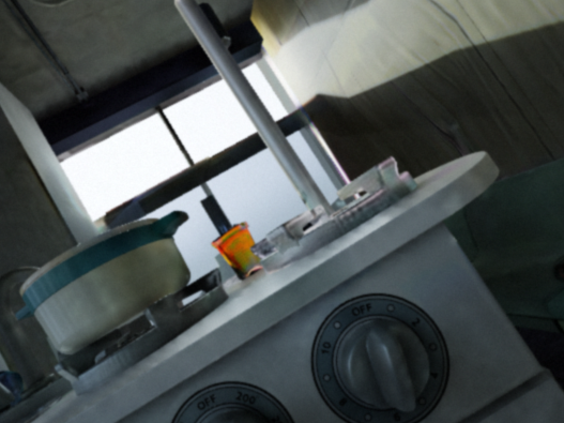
Need depth of point x=109, y=421 from the camera. In cm, please. No need to be exact. Tell me briefly. Point x=109, y=421 appears at a camera distance of 13 centimetres.
What's the z-distance of point x=361, y=413 from the camera? In cm, please. No need to be exact. Tell me briefly. Point x=361, y=413 appears at a camera distance of 14 centimetres.
From this vantage point, how far off is point x=479, y=388? In cm, please. No need to be exact. Tell me briefly. The camera sees point x=479, y=388 at a depth of 15 centimetres.
Which is farther from the spot the photo was taken from, point x=108, y=286 or point x=350, y=409? Tell me briefly. Out of point x=108, y=286 and point x=350, y=409, the one further from the camera is point x=108, y=286.
In this picture, how far from the camera is point x=301, y=380? In cm, please. No need to be exact. Tell me briefly. In this image, the depth of point x=301, y=380 is roughly 14 centimetres.
Where along the depth axis is point x=295, y=410, counting from the camera? In cm, please. No need to be exact. Tell me briefly. Point x=295, y=410 has a depth from the camera of 14 centimetres.
How far apart are point x=109, y=421 and point x=350, y=409 in real space, point to point? In cm, please. No need to be exact. Tell me briefly. In the real scene, point x=109, y=421 and point x=350, y=409 are separated by 10 centimetres, point to point.
